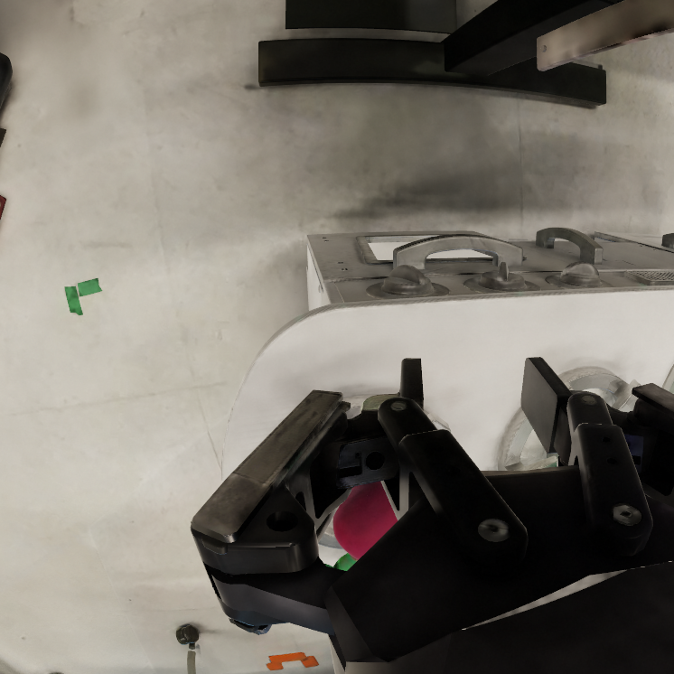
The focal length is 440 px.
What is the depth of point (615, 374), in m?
0.334
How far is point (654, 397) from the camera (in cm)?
11.5
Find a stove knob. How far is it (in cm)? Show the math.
Location: (411, 276)
Edges: (383, 280), (430, 280)
Apparent size = 430 - 383 = 47 px
Physical size ≈ 3.3 cm
Depth = focal length × physical size / apparent size = 440 × 3.3 / 47 = 30.9 cm
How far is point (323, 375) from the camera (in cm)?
27.0
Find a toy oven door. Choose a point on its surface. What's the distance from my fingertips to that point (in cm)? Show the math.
Where the fingertips would meet: pixel (470, 378), depth ≈ 17.1 cm
Toy oven door: pixel (325, 248), depth ≈ 48.7 cm
Ahead = object depth - fingertip depth = 48.7 - 17.1 = 31.6 cm
Right of the fingertips ≈ -11.3 cm
Down from the fingertips ≈ -11.0 cm
Distance = √(ahead² + right² + down²) = √(31.6² + (-11.3)² + (-11.0)²) = 35.3 cm
